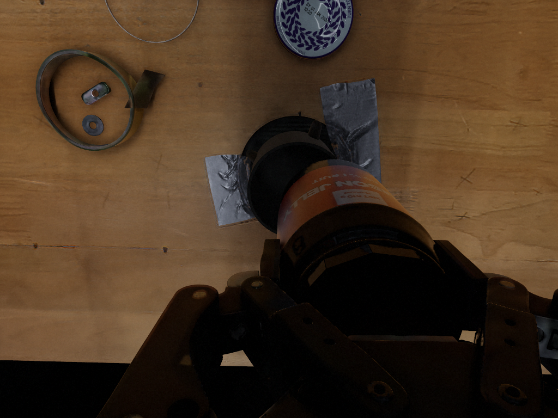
Report the depth value at the metal slot nut at column 103, row 85.
1. 0.680 metres
2. 0.313 metres
3. 0.212 metres
4. 0.461 metres
Answer:
2
Estimate how far from the lens the metal washer at column 98, row 126 is.
1. 0.553 metres
2. 0.194 metres
3. 0.327 metres
Answer:
3
Could you estimate how far the surface at column 494, row 55 is from the camera?
1. 0.524 metres
2. 0.309 metres
3. 1.510 metres
4. 0.890 metres
Answer:
2
Camera distance of the surface at column 10, row 181?
1. 0.237 metres
2. 0.347 metres
3. 0.161 metres
Answer:
2
How far does the camera sit from the surface at column 557, row 167?
1. 0.340 metres
2. 0.213 metres
3. 0.544 metres
4. 0.133 metres
Answer:
1
